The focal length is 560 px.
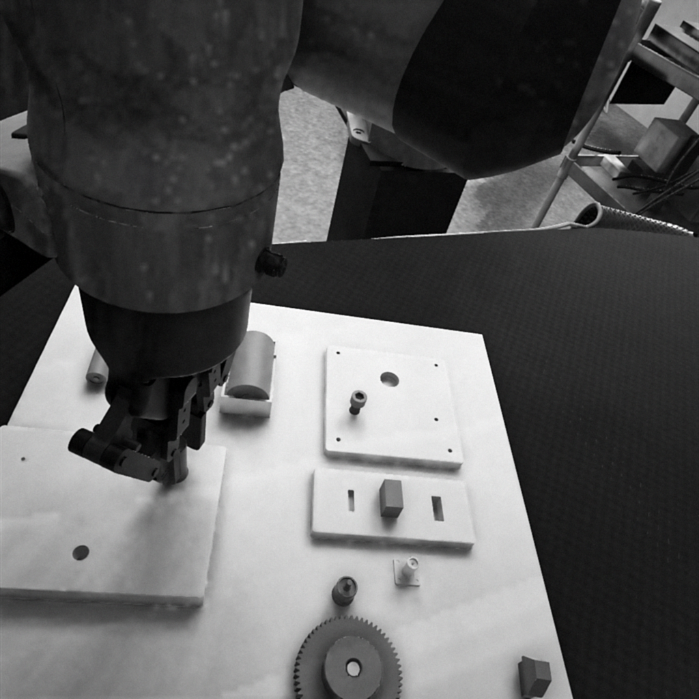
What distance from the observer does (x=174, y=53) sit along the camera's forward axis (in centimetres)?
14.4

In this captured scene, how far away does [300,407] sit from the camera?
1.480ft

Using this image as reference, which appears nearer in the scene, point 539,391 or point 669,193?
point 539,391

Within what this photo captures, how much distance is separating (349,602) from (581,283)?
0.483 metres

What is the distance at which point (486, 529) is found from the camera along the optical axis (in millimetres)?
411

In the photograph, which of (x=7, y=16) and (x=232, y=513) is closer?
(x=7, y=16)

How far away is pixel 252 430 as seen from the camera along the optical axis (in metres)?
0.427

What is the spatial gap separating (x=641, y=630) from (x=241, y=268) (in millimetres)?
380

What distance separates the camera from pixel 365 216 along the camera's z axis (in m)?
0.825

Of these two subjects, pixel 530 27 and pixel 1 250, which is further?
pixel 1 250

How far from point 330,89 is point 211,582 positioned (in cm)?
29.0

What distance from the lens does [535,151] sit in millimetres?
199

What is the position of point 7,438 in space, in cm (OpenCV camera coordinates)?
(-22.7, 5.9, 36.9)

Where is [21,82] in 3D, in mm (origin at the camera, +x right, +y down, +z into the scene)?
(-336, -273, 569)

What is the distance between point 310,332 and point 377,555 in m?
0.211

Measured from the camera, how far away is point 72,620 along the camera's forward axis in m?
0.318

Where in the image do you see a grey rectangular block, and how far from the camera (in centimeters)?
(394,507), 38.1 centimeters

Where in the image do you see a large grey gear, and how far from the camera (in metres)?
[375,663], 0.316 metres

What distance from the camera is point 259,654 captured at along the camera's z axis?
1.068 feet

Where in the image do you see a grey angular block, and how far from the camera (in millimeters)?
[532,672], 330 millimeters
